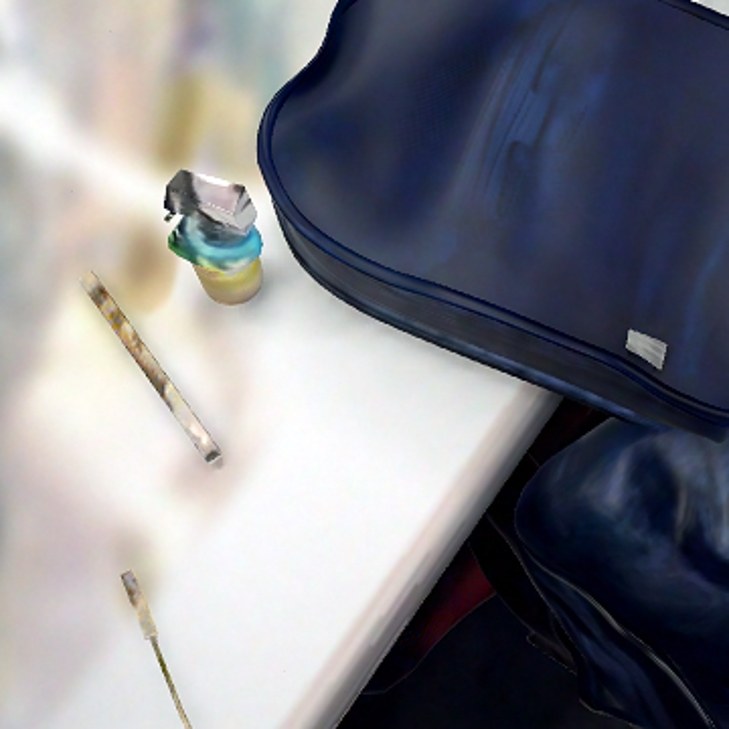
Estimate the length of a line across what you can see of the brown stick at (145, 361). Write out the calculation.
Real size ≈ 17.5 cm
Edge pixels: (83, 273), (216, 460)
Size in the image = √((216 - 83)² + (460 - 273)²) = 229 px
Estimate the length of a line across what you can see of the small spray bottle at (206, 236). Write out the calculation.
Real size ≈ 6.3 cm
Edge pixels: (168, 236), (261, 236)
Size in the image = 261 - 168 = 93 px
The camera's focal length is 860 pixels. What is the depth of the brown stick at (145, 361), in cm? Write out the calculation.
Depth = focal length · real size / size in the image = 860 · 17.5 / 229 = 65.7 cm
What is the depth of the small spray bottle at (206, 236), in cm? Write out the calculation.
Depth = focal length · real size / size in the image = 860 · 6.3 / 93 = 58.3 cm
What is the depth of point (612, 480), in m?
0.60
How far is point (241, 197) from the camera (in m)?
0.54
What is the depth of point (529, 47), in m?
0.62
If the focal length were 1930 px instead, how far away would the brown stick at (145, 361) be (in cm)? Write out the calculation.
Depth = focal length · real size / size in the image = 1930 · 17.5 / 229 = 147.5 cm
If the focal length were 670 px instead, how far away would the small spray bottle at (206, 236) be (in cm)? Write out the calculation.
Depth = focal length · real size / size in the image = 670 · 6.3 / 93 = 45.4 cm
